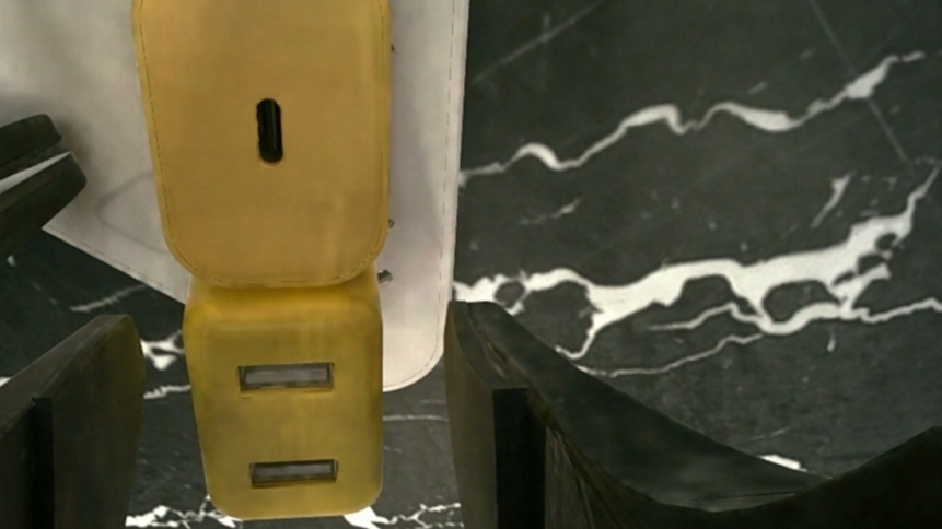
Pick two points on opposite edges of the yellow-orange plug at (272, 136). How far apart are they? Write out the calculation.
Actual size ≈ 2.8 cm
Opposite edges: (147, 136), (389, 136)
Size in pixels = 389 - 147 = 242 px
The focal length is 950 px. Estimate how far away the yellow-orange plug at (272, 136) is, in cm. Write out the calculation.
Depth = focal length × actual size / size in pixels = 950 × 2.8 / 242 = 11.0 cm
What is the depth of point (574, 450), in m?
0.09
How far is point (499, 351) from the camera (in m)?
0.12
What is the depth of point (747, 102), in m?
0.17
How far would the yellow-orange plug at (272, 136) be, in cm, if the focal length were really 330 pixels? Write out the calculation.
Depth = focal length × actual size / size in pixels = 330 × 2.8 / 242 = 3.8 cm
